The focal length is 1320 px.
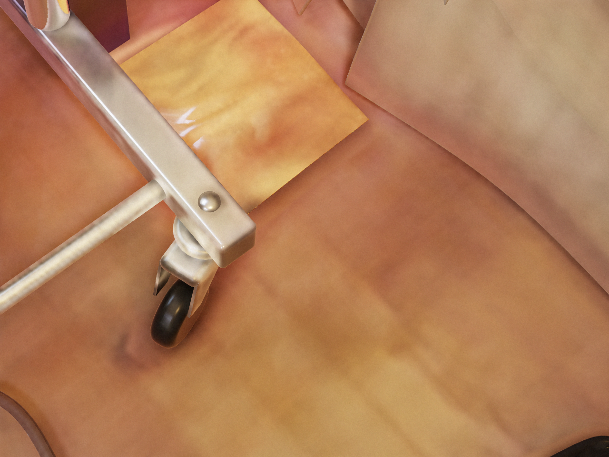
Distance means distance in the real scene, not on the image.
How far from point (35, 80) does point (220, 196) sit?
0.755 feet

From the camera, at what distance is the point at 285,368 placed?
832 mm

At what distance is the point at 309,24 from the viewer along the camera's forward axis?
93.2cm

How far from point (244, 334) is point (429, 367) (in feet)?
0.392

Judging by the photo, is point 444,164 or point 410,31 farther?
point 444,164

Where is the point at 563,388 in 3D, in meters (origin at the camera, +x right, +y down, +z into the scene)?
(0.165, 0.102, 0.840)

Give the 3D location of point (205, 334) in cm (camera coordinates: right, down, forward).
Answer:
(-6.3, 6.7, 83.7)

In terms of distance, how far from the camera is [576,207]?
816 millimetres

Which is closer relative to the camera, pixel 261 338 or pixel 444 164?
pixel 261 338

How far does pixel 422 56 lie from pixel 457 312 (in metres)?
0.167

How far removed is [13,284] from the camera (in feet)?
2.354

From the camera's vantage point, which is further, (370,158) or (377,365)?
(370,158)

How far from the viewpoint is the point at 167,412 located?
0.816m

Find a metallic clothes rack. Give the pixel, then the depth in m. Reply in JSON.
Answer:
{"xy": [178, 180], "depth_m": 0.736}

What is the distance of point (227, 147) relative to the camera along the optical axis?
0.851 meters

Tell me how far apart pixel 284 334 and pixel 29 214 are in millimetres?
185

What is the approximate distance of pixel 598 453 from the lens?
82.1 cm

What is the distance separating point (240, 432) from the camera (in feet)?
2.670
